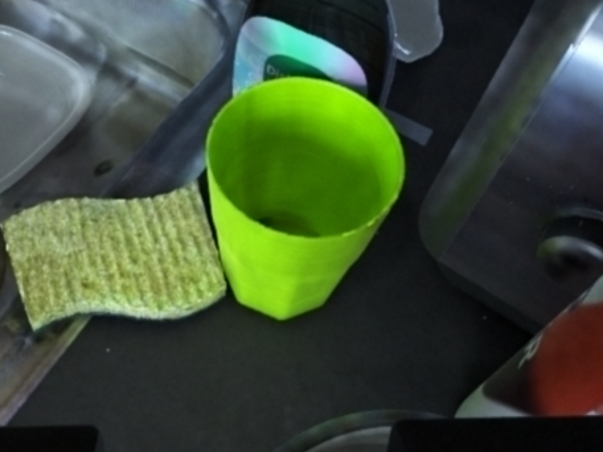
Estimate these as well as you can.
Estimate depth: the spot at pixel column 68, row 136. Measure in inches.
The camera is 22.3in from the spot at pixel column 68, row 136.

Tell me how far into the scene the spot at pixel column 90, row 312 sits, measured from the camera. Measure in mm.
Approximately 360mm.

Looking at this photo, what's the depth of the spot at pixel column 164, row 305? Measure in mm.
The spot at pixel column 164, row 305 sits about 357mm away.

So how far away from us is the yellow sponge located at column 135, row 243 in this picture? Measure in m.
It's about 0.369m away.

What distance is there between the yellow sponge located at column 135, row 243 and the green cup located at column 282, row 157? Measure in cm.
9.3cm or so.

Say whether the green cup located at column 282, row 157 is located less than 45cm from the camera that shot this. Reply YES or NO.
YES.

